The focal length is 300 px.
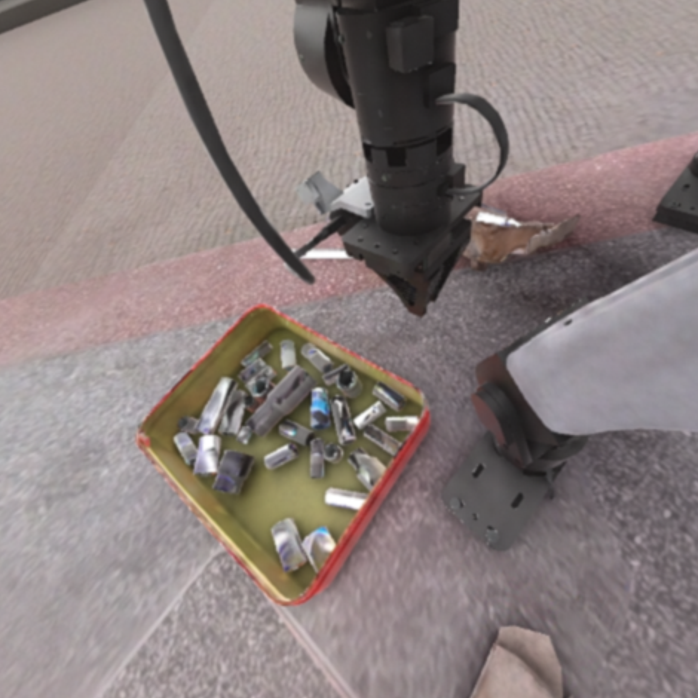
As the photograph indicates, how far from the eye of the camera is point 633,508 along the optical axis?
22.6 centimetres

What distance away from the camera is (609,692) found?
0.179 m

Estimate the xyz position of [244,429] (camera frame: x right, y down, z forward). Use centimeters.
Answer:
(-12.1, 10.5, 38.5)

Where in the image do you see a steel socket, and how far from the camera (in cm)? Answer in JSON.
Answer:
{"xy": [222, 395], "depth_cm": 41.7}

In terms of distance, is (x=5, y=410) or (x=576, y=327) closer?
(x=576, y=327)

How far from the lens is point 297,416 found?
1.266 ft

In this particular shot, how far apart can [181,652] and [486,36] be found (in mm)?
1964

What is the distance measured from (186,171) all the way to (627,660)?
1.683 meters

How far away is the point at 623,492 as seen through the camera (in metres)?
0.235

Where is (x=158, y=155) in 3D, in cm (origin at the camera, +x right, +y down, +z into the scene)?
(-79.2, -82.0, 151.6)

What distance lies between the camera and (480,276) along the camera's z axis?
1.351 feet

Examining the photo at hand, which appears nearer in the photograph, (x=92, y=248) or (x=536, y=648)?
(x=536, y=648)

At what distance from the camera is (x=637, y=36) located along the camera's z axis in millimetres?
952

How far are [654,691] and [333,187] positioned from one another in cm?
45.9

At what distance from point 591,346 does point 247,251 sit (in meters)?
0.597

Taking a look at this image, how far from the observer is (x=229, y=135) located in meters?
1.412

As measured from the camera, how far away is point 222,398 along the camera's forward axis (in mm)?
416

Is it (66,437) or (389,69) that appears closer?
(389,69)
